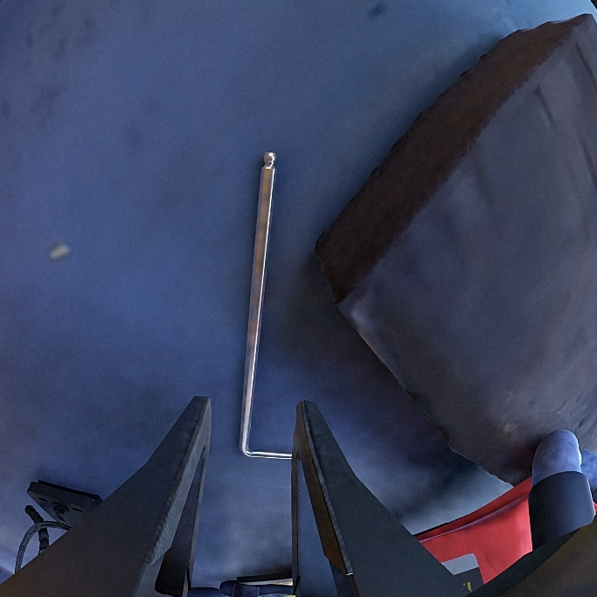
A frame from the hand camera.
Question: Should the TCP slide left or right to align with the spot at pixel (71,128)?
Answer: Left

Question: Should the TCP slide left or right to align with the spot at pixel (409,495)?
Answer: Right

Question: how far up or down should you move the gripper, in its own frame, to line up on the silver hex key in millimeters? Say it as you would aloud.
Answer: Forty-nine millimetres up

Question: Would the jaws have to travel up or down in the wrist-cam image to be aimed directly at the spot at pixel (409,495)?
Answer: Down

